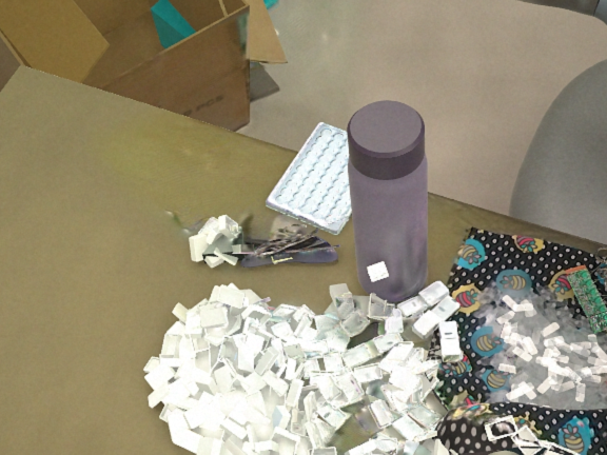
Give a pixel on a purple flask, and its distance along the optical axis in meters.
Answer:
(395,218), 1.072 meters

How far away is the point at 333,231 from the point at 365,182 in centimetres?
21.8

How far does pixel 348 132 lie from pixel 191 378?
12.36 inches

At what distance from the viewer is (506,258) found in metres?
1.21

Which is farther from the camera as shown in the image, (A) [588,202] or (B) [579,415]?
(A) [588,202]

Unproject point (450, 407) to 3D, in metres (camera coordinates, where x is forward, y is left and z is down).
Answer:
(1.122, -0.143, 0.175)

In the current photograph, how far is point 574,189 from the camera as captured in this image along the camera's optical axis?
179.7cm

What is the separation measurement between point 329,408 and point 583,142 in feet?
2.89

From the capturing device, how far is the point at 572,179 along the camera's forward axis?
5.931 feet

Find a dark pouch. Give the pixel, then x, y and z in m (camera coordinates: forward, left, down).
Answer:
[317,246], at (1.239, -0.015, 0.021)

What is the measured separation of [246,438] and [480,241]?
12.88 inches

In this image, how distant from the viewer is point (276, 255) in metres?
1.24

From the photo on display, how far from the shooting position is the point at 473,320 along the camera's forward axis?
117.7 cm

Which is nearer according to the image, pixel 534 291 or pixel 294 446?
pixel 294 446

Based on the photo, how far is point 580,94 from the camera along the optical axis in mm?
1910

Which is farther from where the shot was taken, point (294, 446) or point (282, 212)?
point (282, 212)

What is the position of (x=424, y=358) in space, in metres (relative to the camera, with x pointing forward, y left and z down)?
(1.159, -0.121, 0.132)

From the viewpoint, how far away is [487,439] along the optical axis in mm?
1049

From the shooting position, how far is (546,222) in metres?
1.78
